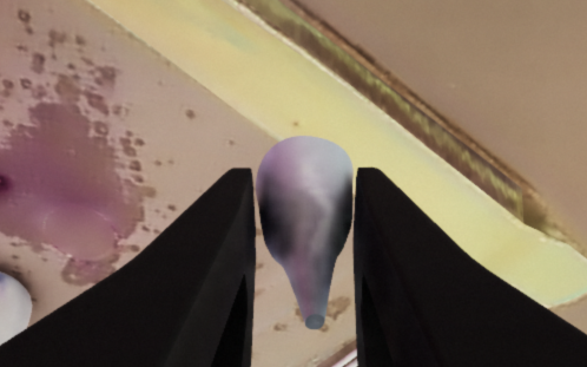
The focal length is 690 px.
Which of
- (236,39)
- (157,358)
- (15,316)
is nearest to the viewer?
(157,358)

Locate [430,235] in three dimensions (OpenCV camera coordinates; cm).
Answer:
(1.3, 0.5, 6.5)

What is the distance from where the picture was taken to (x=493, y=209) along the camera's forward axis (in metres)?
0.193

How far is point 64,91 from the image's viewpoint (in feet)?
0.581

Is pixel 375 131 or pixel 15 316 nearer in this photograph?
pixel 375 131

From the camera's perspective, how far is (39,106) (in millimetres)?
180

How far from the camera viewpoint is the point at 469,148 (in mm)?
195

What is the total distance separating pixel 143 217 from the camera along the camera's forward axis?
20.1cm

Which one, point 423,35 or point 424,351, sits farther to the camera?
point 423,35

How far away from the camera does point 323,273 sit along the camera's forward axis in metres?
0.081

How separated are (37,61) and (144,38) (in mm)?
29

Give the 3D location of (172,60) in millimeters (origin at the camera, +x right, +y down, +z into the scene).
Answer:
(-30, -30, 170)

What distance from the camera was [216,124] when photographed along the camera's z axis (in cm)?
18.1

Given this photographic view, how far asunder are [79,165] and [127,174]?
0.013 meters

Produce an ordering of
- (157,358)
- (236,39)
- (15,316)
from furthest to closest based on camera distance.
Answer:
(15,316), (236,39), (157,358)

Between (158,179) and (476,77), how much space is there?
0.091 metres

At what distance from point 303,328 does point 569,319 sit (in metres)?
0.095

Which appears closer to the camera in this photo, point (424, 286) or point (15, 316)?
point (424, 286)

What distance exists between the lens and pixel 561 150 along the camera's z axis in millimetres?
196

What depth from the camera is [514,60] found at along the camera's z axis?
17.8cm

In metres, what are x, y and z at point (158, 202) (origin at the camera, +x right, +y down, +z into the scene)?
(-0.038, 0.005, 0.197)

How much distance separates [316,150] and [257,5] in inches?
3.24
